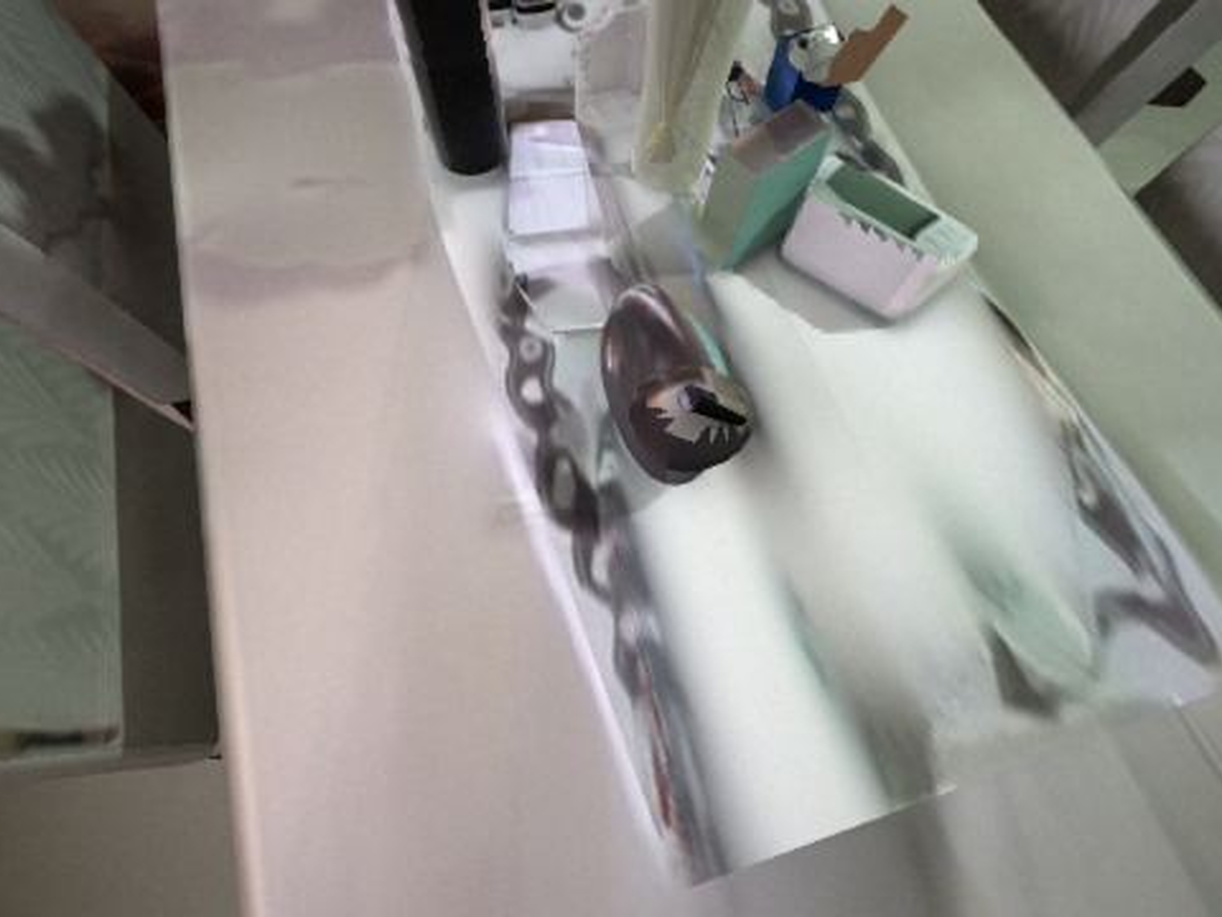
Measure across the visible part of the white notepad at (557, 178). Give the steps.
True size ≈ 7.8 cm
Edge pixels: (509, 182), (590, 176)
Size in the image = √((590 − 509)² + (182 − 176)²) = 81 px
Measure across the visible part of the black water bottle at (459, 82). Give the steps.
True size ≈ 7.3 cm
Edge pixels: (417, 92), (498, 73)
Size in the image = √((498 − 417)² + (92 − 73)²) = 83 px
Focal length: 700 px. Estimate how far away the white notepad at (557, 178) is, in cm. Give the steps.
Depth = focal length × true size ÷ size in the image = 700 × 7.8 ÷ 81 = 67.4 cm
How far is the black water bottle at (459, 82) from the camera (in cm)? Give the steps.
Depth = focal length × true size ÷ size in the image = 700 × 7.3 ÷ 83 = 61.6 cm
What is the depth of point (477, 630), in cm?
51.7
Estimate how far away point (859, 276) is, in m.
0.588
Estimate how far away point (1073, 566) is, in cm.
52.3
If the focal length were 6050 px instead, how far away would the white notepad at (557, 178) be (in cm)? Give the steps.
Depth = focal length × true size ÷ size in the image = 6050 × 7.8 ÷ 81 = 582.6 cm
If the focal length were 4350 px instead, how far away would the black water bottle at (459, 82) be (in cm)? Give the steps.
Depth = focal length × true size ÷ size in the image = 4350 × 7.3 ÷ 83 = 382.6 cm
